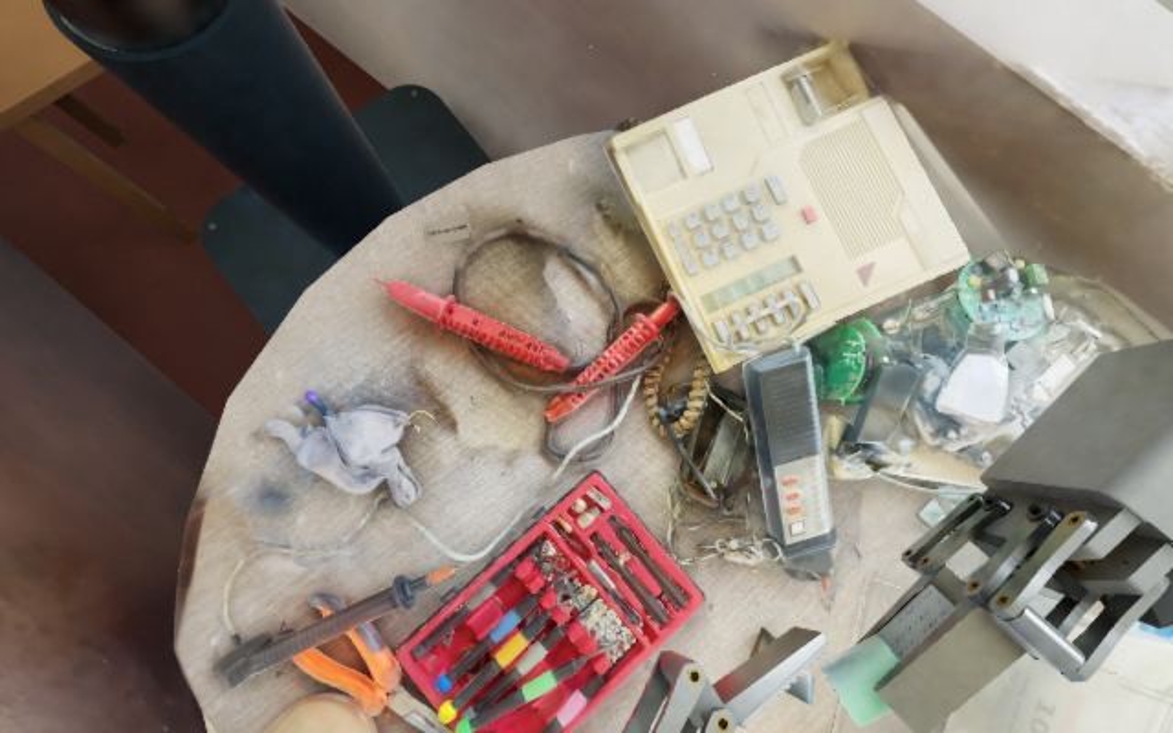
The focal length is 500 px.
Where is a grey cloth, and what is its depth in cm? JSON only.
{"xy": [356, 437], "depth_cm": 40.5}
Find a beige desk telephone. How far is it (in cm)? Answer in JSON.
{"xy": [818, 200], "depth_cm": 40.4}
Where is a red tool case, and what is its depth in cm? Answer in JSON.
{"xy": [600, 623], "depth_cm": 41.0}
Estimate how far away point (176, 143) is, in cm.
123.3
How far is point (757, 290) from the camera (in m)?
0.399
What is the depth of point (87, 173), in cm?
93.1
